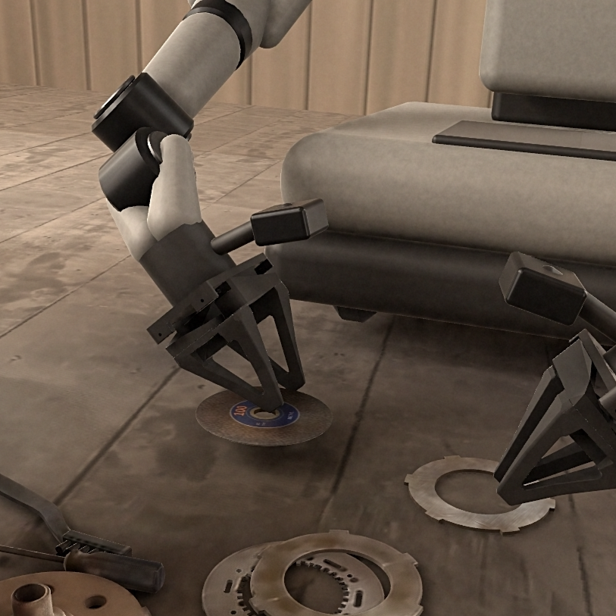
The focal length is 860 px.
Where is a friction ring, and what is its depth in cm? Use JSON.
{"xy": [402, 602], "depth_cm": 46.8}
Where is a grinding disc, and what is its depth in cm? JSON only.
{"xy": [238, 420], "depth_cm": 61.6}
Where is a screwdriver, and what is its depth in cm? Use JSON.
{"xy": [142, 576], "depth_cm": 46.3}
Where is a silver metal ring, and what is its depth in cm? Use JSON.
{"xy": [459, 519], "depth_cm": 55.4}
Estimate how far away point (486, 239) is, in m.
0.750
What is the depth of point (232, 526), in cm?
53.5
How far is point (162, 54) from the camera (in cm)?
71.9
